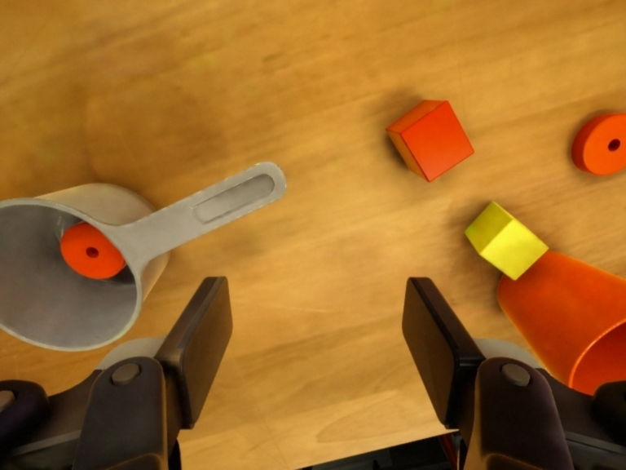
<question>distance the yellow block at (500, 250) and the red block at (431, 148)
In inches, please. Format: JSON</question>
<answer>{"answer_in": 3.2}</answer>
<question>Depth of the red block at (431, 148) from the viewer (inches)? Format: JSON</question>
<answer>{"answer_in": 6.7}</answer>
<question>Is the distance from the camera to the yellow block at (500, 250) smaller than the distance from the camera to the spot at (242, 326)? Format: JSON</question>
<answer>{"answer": true}</answer>
